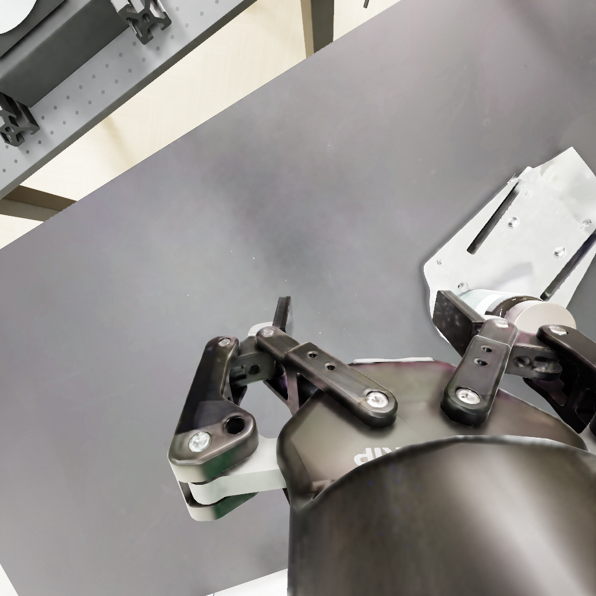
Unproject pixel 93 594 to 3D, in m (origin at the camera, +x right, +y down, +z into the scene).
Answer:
(-0.380, 0.550, 0.513)

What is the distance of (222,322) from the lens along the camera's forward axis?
1.424 feet

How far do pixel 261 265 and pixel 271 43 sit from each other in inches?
45.87

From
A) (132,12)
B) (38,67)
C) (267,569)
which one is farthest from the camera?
(267,569)

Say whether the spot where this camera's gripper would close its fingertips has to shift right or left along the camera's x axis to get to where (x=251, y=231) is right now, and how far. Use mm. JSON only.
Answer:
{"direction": "left", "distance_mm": 109}

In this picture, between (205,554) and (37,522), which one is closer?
(205,554)

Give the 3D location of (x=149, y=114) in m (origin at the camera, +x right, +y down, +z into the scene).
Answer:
(-0.625, -0.772, 1.165)

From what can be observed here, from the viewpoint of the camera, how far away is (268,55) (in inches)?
43.03

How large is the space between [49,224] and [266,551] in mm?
649

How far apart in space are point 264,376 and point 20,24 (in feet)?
1.75

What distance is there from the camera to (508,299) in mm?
282

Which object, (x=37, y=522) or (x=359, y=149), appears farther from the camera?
(x=37, y=522)

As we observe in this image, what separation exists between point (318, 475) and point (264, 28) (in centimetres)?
150.4

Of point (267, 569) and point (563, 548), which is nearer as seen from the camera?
point (563, 548)

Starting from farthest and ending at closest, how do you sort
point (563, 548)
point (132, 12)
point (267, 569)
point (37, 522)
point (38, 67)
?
1. point (37, 522)
2. point (267, 569)
3. point (38, 67)
4. point (132, 12)
5. point (563, 548)

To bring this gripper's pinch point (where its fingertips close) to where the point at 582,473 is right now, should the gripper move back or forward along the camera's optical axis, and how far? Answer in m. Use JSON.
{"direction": "back", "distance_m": 0.137}

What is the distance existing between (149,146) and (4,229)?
2.650 feet

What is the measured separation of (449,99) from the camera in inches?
14.56

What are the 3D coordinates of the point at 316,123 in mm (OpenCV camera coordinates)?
(26, -247, 390)

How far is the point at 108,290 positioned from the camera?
0.45 metres

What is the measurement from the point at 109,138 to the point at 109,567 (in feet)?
4.74

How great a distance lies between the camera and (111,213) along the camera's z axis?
436 mm

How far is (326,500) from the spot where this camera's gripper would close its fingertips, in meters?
0.14

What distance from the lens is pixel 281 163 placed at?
0.40 meters

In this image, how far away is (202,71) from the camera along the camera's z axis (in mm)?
1125

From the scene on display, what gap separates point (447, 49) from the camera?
364 millimetres

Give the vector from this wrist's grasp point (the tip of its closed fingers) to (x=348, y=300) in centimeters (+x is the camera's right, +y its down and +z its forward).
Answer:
(3.5, 0.3, 23.3)
